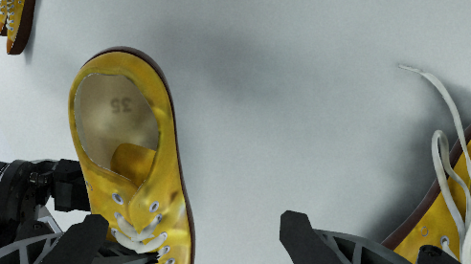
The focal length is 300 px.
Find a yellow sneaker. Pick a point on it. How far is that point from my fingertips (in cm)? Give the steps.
Where the fingertips would meet: at (186, 223), depth ≈ 12.4 cm
Yellow sneaker: at (136, 159), depth ≈ 16.1 cm
Ahead = object depth - fingertip depth = 16.1 - 12.4 = 3.7 cm
Right of the fingertips ≈ -2.8 cm
Down from the fingertips ≈ -2.5 cm
Total distance = √(ahead² + right² + down²) = √(3.7² + (-2.8)² + (-2.5)²) = 5.3 cm
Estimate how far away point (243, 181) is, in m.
0.29
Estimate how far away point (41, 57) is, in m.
0.57
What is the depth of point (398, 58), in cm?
18.6
